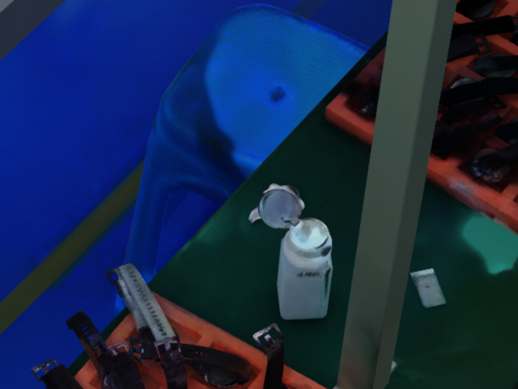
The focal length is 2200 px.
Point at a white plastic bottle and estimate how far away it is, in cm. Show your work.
Pixel: (312, 245)
Edges: (287, 191), (315, 318)
Size in the image = sqrt((315 - 287)**2 + (318 - 191)**2) = 130 px
True size ~ 15.0 cm
Depth = focal length * true size / size in the image = 2200 * 15.0 / 130 = 253.8 cm
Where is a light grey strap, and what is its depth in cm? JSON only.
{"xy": [135, 306], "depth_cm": 239.6}
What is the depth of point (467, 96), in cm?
260.0
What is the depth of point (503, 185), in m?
2.55
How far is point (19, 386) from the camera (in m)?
3.28
